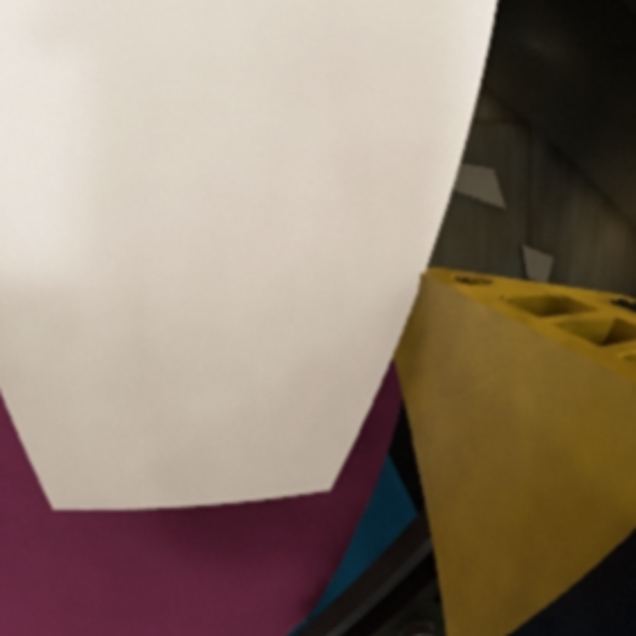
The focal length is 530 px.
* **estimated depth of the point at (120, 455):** 3 inches
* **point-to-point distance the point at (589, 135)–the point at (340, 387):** 22 inches
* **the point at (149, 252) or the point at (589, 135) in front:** The point at (149, 252)
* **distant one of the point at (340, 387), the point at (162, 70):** The point at (340, 387)
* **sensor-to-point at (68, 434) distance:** 3 inches
